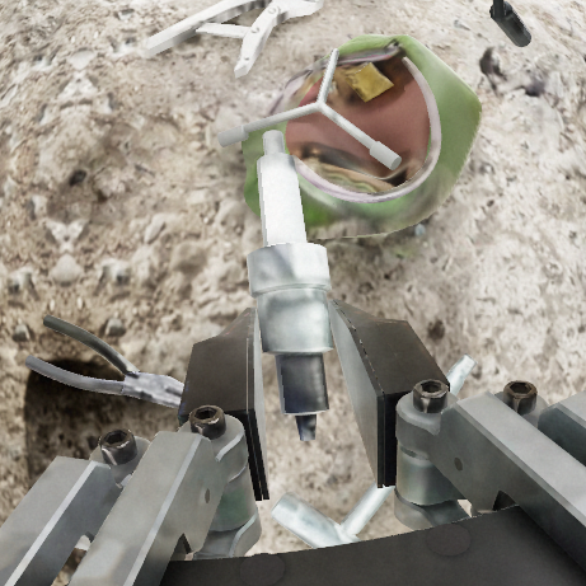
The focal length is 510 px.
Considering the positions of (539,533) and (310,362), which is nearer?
(539,533)

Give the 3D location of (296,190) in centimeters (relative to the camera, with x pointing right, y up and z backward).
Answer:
(0.1, 2.8, -13.7)

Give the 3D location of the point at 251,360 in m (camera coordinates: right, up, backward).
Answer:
(-0.008, -0.012, -0.093)

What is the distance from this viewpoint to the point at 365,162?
35.4cm

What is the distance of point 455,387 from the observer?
1.128ft

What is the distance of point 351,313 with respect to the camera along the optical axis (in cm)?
11.6

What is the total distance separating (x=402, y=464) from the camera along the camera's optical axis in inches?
2.90

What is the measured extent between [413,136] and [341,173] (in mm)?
60

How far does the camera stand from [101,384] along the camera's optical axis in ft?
1.112

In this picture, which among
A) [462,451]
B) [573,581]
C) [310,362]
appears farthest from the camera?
[310,362]

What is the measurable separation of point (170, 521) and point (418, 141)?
1.063 feet

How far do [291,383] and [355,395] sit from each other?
2.6 centimetres

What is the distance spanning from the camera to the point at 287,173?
0.136 meters

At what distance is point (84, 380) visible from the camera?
13.39 inches

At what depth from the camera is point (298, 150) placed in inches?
13.54

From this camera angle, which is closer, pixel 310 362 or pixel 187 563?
pixel 187 563

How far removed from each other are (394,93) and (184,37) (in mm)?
202
